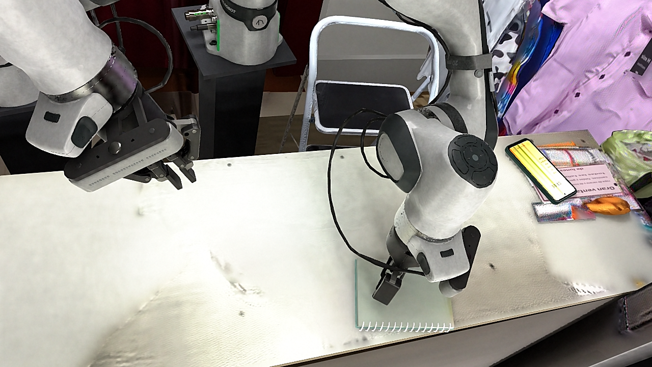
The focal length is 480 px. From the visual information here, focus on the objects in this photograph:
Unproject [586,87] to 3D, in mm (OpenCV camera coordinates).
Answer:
(743, -273, 1380)

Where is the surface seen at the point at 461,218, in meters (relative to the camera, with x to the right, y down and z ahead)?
(0.175, 0.045, 0.624)

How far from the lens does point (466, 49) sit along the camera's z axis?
25.66 inches

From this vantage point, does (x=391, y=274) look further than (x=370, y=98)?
No

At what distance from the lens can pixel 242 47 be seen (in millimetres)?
1070

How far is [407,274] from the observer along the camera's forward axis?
88.0 cm

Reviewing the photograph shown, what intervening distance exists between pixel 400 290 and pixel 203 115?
2.621 feet

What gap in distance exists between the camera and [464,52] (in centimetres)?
65.6

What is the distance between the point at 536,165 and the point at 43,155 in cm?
112.3

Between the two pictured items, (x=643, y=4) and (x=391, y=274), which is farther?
(x=643, y=4)

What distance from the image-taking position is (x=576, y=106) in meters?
1.410

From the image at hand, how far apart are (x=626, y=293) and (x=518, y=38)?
0.808 metres

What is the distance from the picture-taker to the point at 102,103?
492 mm

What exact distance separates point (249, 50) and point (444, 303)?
672 millimetres

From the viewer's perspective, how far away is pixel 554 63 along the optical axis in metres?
1.425

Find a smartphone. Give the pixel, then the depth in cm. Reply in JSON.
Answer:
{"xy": [546, 181], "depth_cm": 107.8}

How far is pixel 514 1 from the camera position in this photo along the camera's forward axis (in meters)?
1.444
